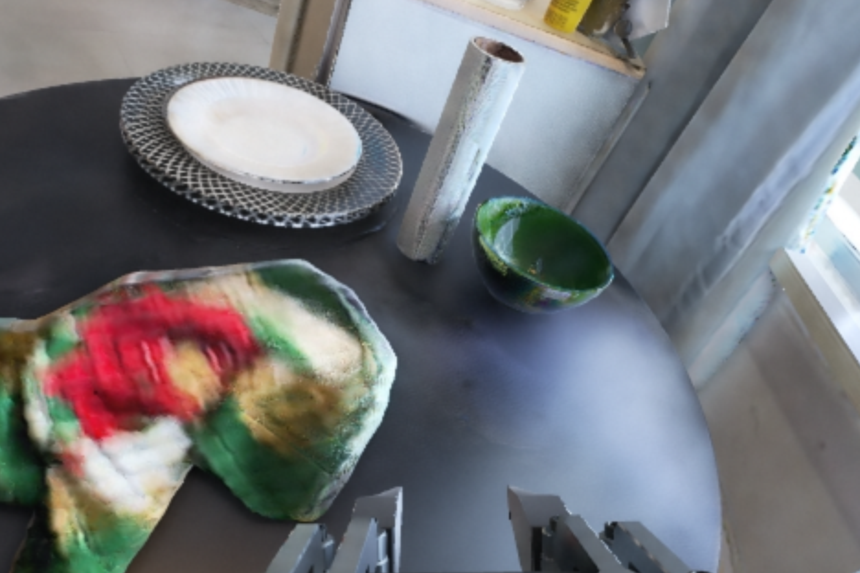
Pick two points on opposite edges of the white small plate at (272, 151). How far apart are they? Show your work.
True span ≈ 19.1 cm
Opposite edges: (165, 97), (358, 161)
Apparent span = √((358 − 165)² + (161 − 97)²) = 203 px
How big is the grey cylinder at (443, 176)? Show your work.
True span ≈ 20.5 cm
Opposite edges: (409, 256), (502, 42)
Apparent span = √((502 − 409)² + (256 − 42)²) = 233 px
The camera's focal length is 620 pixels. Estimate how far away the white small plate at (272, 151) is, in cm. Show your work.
Distance = focal length × true span / apparent span = 620 × 19.1 / 203 = 58.3 cm
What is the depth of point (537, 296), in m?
0.518
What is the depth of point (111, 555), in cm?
31.2
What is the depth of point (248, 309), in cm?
46.4
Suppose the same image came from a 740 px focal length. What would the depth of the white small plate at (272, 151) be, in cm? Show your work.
Distance = focal length × true span / apparent span = 740 × 19.1 / 203 = 69.6 cm
